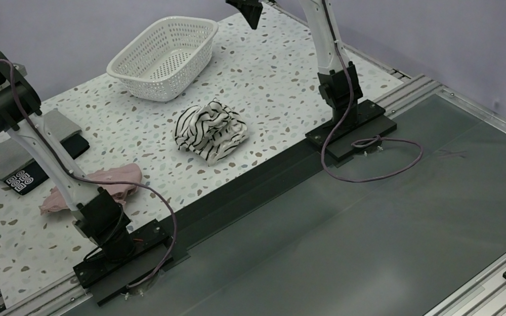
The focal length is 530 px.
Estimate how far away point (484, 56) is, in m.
1.231
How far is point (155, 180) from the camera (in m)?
1.305
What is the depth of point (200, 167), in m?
1.312
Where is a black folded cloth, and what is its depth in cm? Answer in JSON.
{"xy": [20, 183], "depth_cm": 135.2}
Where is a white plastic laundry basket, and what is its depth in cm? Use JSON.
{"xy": [180, 78], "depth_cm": 150.9}
